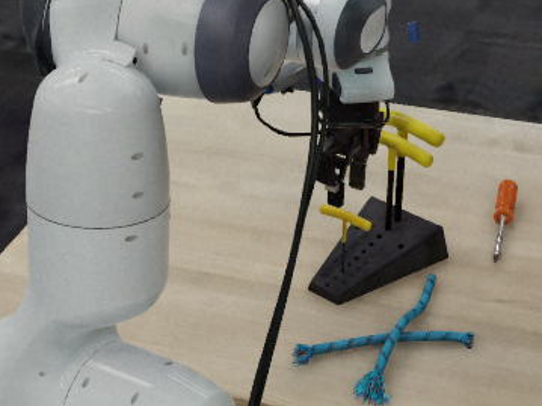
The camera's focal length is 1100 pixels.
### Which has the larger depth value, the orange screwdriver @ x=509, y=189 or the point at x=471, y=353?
orange screwdriver @ x=509, y=189

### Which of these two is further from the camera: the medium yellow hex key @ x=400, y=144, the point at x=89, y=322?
medium yellow hex key @ x=400, y=144

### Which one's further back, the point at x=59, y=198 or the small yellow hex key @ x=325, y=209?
small yellow hex key @ x=325, y=209

